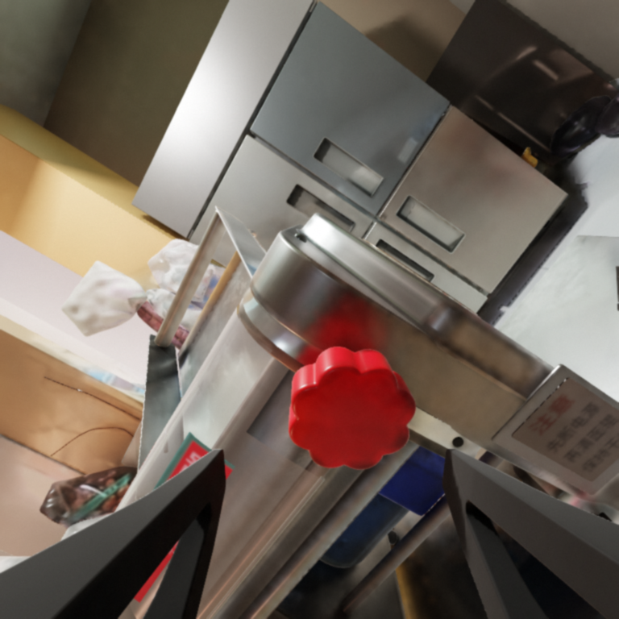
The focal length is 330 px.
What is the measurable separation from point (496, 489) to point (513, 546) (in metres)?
0.371

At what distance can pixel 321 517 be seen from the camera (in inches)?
8.67

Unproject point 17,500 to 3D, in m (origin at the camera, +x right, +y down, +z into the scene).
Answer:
(-0.729, 0.476, 0.811)

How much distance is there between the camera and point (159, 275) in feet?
5.233

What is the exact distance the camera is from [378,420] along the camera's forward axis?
0.374 ft

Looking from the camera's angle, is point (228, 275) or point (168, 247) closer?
point (228, 275)

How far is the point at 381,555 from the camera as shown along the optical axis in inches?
16.74

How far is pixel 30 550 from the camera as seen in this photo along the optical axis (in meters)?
0.854

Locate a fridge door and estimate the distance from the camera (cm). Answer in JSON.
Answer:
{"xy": [479, 198], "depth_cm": 157.2}

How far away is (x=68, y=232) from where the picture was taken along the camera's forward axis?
1.602 m

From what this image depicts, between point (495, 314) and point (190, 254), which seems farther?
point (495, 314)

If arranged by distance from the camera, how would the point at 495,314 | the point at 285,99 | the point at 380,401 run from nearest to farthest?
the point at 380,401 < the point at 285,99 < the point at 495,314

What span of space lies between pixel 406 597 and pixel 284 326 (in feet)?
1.523

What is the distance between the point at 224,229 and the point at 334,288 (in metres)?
0.374

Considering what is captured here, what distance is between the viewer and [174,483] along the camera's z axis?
0.074 m

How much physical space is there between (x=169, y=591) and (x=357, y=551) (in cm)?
35.1

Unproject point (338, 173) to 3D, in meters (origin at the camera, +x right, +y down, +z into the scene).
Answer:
(0.142, -0.655, 1.569)

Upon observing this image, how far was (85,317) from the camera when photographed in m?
1.524
